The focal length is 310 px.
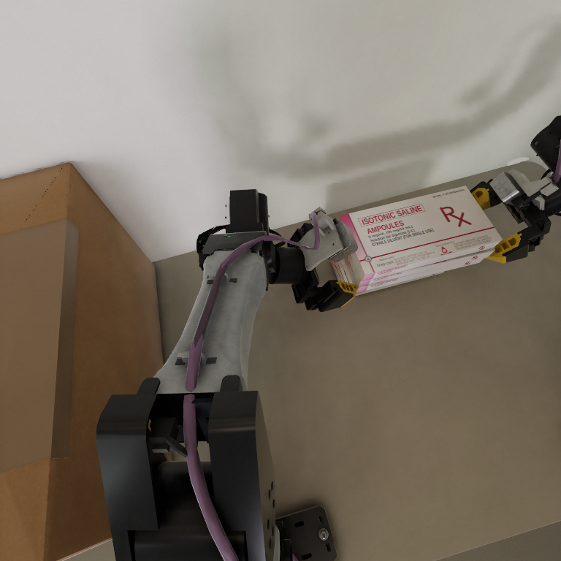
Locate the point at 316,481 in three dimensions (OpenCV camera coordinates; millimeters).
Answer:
(61, 342, 534)

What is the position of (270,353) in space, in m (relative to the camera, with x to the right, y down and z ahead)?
(-0.020, 0.148, 0.639)

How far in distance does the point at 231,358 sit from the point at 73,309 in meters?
0.289

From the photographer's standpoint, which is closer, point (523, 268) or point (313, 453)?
point (313, 453)

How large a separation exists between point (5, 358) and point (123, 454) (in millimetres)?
279

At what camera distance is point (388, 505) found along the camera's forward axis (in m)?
0.511

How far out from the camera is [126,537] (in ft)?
0.604

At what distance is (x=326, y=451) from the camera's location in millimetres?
553

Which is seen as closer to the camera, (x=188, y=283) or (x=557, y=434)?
(x=557, y=434)

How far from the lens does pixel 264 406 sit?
0.595 m

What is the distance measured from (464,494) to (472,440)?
0.084 meters

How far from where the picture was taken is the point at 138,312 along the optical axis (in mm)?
589

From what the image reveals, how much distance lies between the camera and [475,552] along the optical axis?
3.385 feet

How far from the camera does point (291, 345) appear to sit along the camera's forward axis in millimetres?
643

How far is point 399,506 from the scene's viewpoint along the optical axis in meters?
0.509

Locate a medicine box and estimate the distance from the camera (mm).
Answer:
[383, 284], 523 mm

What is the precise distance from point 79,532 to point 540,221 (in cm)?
70.6

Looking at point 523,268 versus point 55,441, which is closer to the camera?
point 55,441
